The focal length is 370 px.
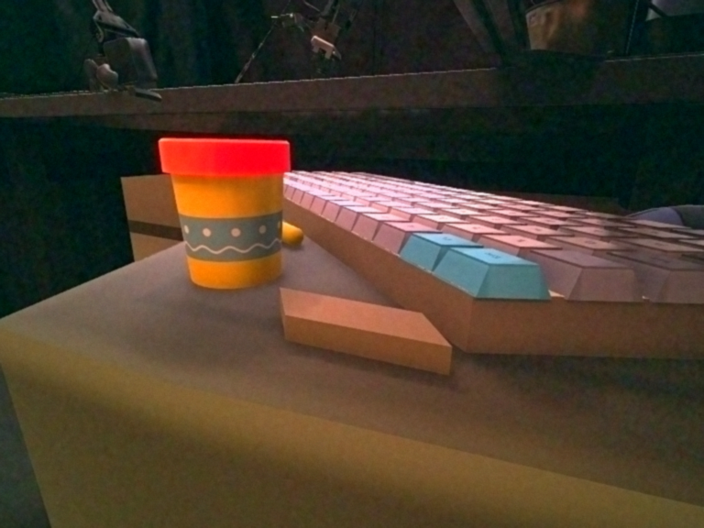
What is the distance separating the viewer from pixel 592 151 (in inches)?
28.77

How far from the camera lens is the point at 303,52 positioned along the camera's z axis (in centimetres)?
114.3

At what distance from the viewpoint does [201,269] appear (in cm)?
13.5

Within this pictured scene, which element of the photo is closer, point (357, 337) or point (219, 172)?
point (357, 337)

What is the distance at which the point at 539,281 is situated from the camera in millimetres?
90

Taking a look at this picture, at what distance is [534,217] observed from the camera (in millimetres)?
151

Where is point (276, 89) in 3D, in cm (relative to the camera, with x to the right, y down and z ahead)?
(-7.3, -16.8, 35.6)

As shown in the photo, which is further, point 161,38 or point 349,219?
point 161,38

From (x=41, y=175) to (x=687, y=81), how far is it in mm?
1081

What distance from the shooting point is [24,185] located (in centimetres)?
79.8

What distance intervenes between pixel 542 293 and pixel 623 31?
549mm

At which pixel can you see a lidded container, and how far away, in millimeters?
(225, 235), 128 millimeters

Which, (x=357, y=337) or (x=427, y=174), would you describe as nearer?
(x=357, y=337)

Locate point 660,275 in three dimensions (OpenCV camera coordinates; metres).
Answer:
(0.076, 0.003, 0.091)

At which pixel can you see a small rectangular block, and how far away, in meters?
(412, 328), 0.093 meters

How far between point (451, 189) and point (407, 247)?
0.470ft

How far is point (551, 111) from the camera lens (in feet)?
0.99

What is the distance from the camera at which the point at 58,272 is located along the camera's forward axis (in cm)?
88.2
